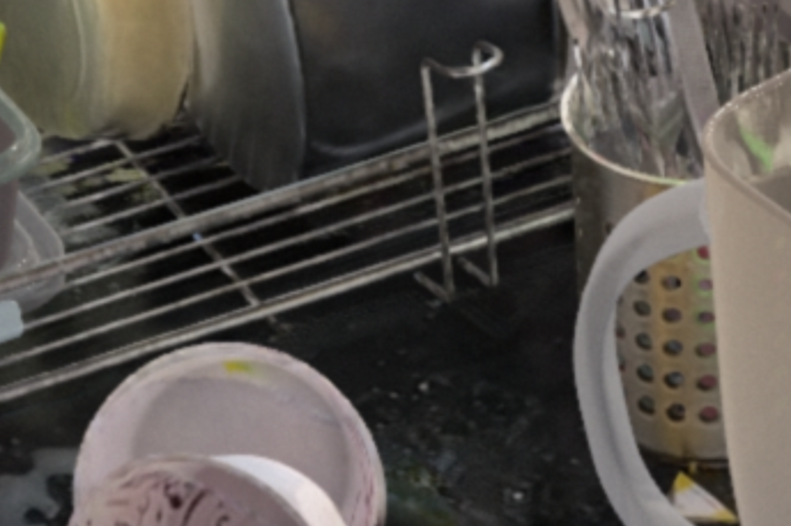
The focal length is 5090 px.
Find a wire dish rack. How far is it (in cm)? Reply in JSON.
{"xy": [394, 265], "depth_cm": 206.4}
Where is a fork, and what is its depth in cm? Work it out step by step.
Position in the image: (661, 97)
Edge pixels: (625, 83), (680, 74)
Span in the image = sqrt((680 - 625)**2 + (83 - 74)**2) = 56 px
Physical span ~ 2.2 cm
Distance = focal length * physical span / span in the image = 5090 * 2.2 / 56 = 200.0 cm
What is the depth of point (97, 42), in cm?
207.9
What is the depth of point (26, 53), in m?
2.151
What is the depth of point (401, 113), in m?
2.027
